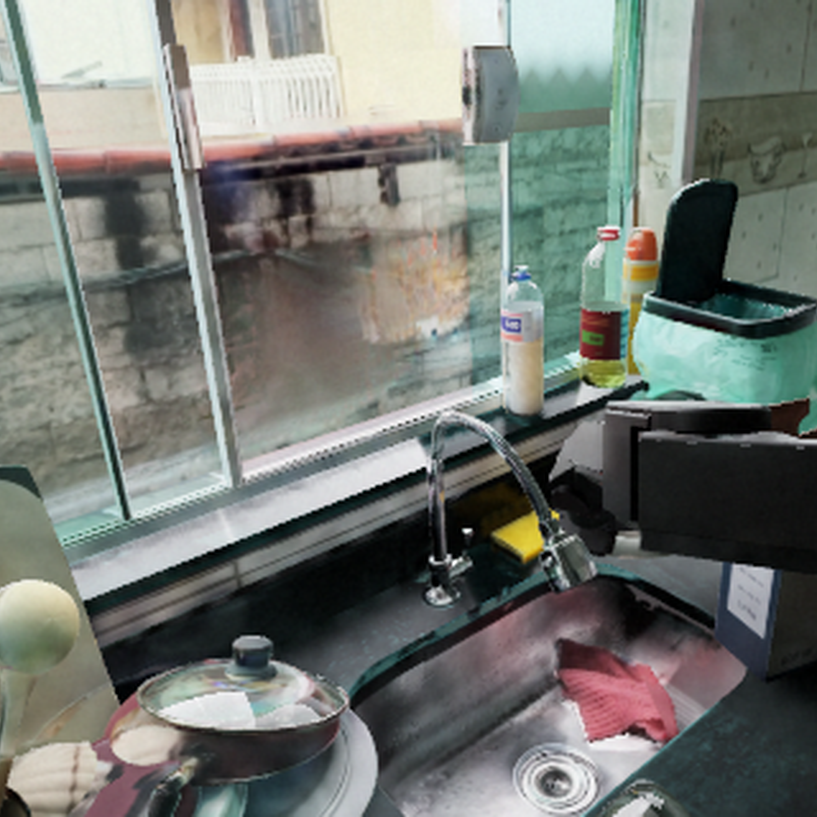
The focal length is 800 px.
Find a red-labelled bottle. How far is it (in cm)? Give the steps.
Pixel: (608, 358)
Edges: (605, 243), (605, 387)
Apparent size = 387 - 243 = 144 px
Actual size ≈ 23.2 cm
Distance = focal length * actual size / apparent size = 800 * 23.2 / 144 = 128.9 cm
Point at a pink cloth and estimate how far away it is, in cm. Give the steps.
Pixel: (603, 713)
Edges: (562, 690), (665, 690)
Apparent size = 665 - 562 = 103 px
Actual size ≈ 13.5 cm
Distance = focal length * actual size / apparent size = 800 * 13.5 / 103 = 104.9 cm
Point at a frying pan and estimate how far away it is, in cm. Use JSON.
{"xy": [225, 754], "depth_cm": 70.7}
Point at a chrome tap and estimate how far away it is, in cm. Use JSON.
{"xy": [560, 557], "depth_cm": 80.6}
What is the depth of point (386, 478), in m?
1.043
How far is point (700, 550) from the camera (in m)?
0.538
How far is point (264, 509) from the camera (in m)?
0.978
